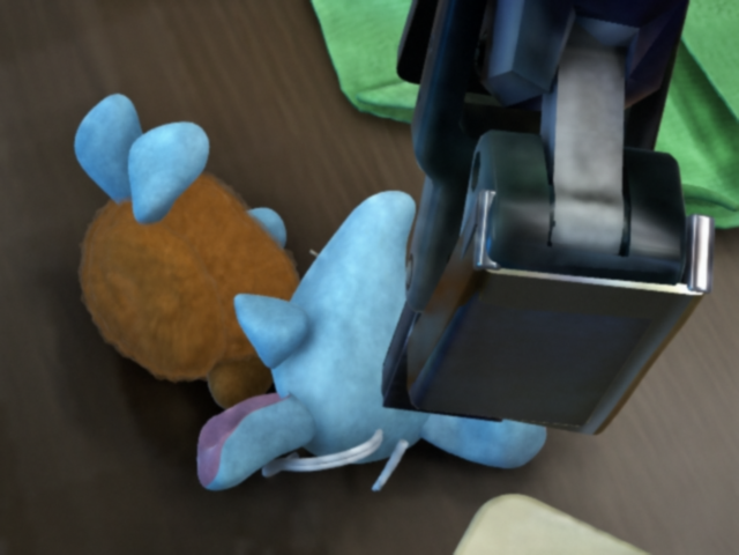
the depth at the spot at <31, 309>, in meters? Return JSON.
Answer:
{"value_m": 0.543}
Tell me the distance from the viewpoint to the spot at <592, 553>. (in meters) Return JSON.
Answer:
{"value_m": 0.398}
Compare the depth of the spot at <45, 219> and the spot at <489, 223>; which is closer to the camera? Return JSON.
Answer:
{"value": "spot at <489, 223>"}
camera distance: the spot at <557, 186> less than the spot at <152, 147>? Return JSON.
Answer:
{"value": true}
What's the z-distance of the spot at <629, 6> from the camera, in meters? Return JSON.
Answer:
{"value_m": 0.337}
